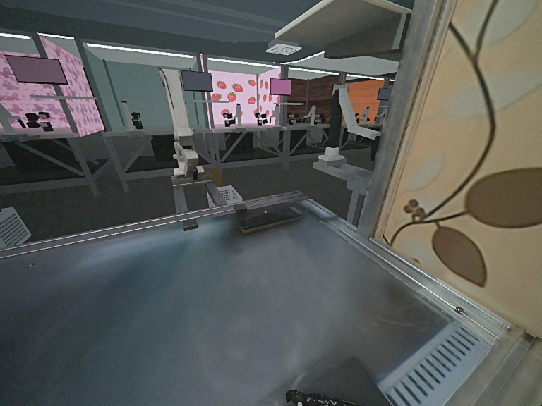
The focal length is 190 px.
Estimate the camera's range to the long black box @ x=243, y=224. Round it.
16 inches
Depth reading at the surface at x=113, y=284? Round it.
12 inches
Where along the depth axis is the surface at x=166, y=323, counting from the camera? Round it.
9 inches
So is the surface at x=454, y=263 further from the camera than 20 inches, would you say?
no
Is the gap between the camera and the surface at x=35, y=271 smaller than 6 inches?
no
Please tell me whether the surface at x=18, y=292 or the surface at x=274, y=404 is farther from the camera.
the surface at x=18, y=292
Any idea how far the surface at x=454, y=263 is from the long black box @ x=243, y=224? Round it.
14 inches
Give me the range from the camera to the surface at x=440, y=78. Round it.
10 inches
